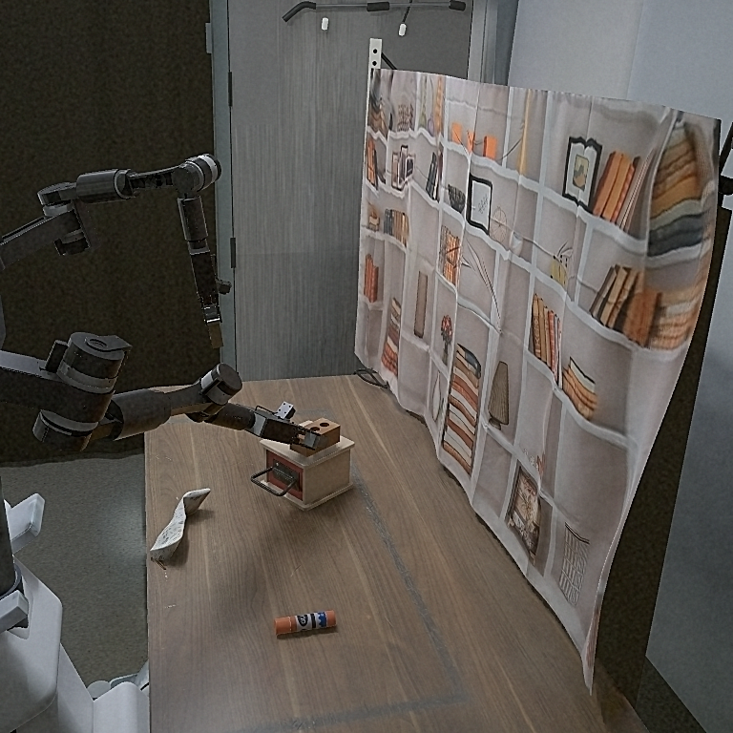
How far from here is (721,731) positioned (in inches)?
94.08

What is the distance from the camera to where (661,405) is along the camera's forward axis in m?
1.151

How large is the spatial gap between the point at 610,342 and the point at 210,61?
8.009 feet

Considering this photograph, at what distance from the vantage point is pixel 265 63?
332.0 cm

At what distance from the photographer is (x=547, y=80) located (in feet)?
10.497

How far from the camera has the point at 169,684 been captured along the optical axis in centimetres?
137.7

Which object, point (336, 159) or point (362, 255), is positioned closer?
point (362, 255)

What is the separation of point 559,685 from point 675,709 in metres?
1.355

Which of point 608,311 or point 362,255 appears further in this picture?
point 362,255

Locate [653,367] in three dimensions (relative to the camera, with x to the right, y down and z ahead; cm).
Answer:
(39.1, 0.2, 118.7)

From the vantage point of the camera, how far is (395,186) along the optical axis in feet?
7.528

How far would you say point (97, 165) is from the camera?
3237 mm

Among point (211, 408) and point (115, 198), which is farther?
point (115, 198)

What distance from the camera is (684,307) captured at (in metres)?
1.114

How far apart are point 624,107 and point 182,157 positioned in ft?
7.923

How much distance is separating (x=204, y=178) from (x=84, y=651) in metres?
1.640

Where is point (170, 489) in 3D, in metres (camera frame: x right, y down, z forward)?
(-0.430, 0.269, 1.908)
